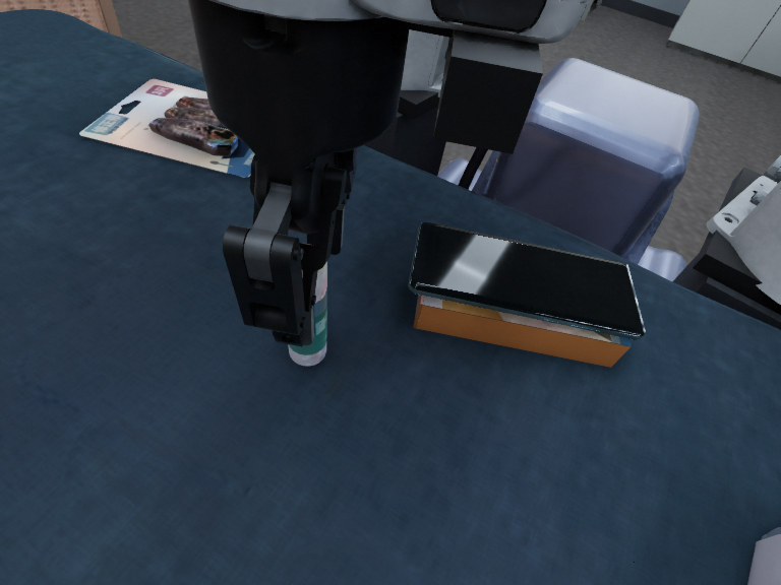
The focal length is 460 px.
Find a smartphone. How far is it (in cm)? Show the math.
Position in the image: (504, 266)
Edge pixels: (413, 256), (637, 303)
Size in the image = √((637 − 413)² + (303 − 256)²) = 229 px
Actual size ≈ 16.6 cm
Distance = focal length × actual size / size in the image = 460 × 16.6 / 229 = 33.3 cm
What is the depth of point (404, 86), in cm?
53.6
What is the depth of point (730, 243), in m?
0.429
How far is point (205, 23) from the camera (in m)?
0.140
